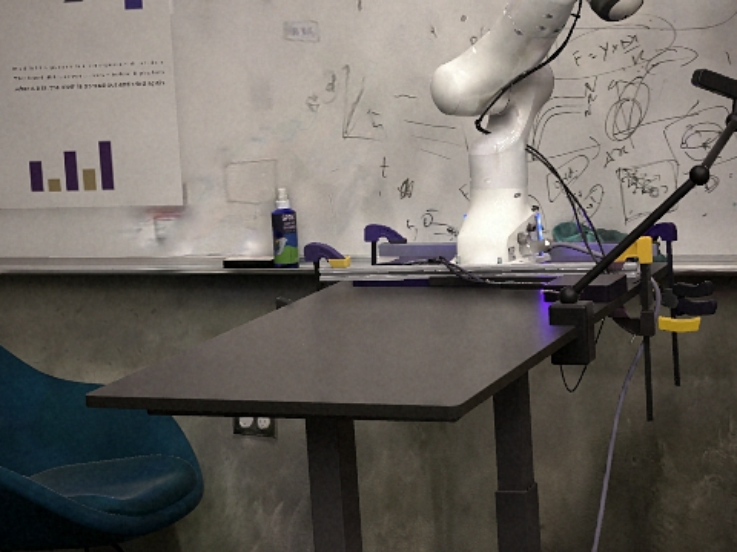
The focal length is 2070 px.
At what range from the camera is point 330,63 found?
4.686 metres

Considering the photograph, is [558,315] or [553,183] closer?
[558,315]

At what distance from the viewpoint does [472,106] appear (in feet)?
12.565

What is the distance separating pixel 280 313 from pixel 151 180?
4.406 ft

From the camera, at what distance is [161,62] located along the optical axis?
4835mm

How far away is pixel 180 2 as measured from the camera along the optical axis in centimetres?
479.7

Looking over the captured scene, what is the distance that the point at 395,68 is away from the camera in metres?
4.632

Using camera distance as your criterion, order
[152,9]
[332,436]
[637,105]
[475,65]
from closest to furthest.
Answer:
1. [332,436]
2. [475,65]
3. [637,105]
4. [152,9]

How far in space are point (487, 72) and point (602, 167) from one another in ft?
2.528

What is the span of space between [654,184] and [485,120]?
1.328ft

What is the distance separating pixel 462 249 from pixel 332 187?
36.99 inches

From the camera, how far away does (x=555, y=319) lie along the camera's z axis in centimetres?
335.3

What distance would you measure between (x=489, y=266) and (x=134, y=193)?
1.398 metres

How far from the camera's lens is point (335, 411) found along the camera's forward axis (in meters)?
2.888

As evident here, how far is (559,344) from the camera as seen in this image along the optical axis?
3.252m

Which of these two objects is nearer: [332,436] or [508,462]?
[332,436]

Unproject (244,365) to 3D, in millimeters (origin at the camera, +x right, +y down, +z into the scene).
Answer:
(-190, 138, 3190)

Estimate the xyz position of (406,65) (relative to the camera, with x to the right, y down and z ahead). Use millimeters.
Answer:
(84, -472, 4621)

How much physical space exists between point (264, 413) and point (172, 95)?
1.893 metres

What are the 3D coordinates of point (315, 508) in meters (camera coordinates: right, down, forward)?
(-0.080, 0.352, 3.135)

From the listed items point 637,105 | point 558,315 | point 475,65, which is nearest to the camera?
point 558,315

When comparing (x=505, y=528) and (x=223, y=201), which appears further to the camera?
(x=223, y=201)

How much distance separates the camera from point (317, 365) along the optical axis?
315.4 centimetres
